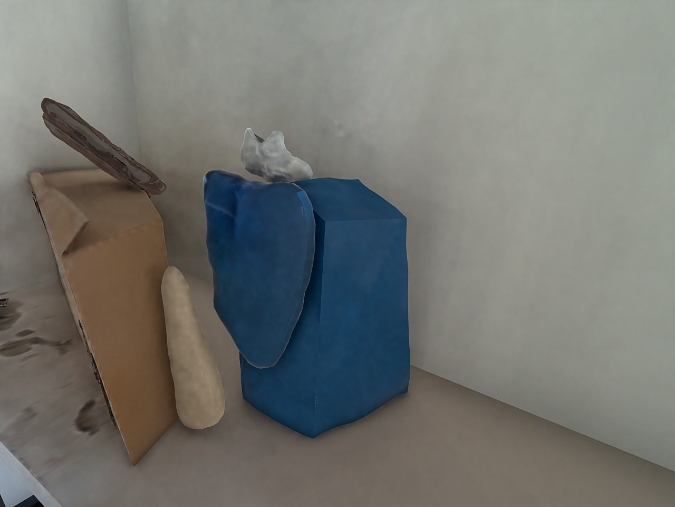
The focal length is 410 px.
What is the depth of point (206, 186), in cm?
26.6
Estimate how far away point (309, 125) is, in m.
0.406
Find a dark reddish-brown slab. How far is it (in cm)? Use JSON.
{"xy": [95, 148], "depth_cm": 37.8}
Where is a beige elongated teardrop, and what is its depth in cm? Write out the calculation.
Position in the image: (200, 369)
Edges: (180, 272), (204, 428)
Apparent size = √((204 - 180)² + (428 - 272)²) = 158 px
Actual size ≈ 10.8 cm
Distance = focal length · actual size / apparent size = 410 · 10.8 / 158 = 28.0 cm
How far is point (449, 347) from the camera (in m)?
0.370
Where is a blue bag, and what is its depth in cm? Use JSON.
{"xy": [277, 282], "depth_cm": 25.0}
